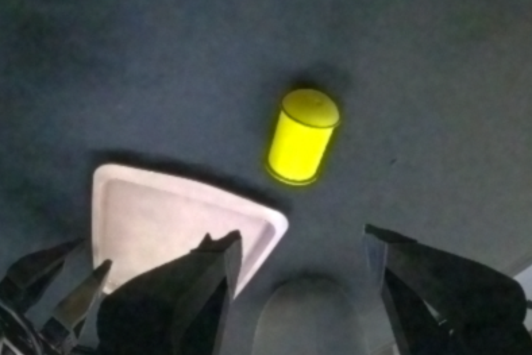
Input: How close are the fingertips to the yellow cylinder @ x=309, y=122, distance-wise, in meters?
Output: Close to 0.057 m.
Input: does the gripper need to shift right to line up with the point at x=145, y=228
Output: No.
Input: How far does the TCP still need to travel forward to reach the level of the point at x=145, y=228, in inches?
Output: Approx. 4.5 in.
